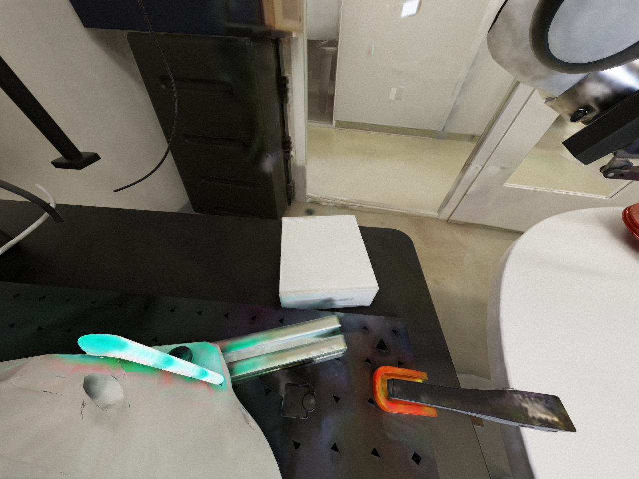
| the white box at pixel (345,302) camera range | 0.193 metres |
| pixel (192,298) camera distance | 0.206 metres |
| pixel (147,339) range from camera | 0.167 metres |
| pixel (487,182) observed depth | 1.222 metres |
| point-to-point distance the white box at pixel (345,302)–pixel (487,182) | 1.498 metres |
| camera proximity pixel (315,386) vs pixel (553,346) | pixel (315,386) |
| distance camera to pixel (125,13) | 0.691 metres |
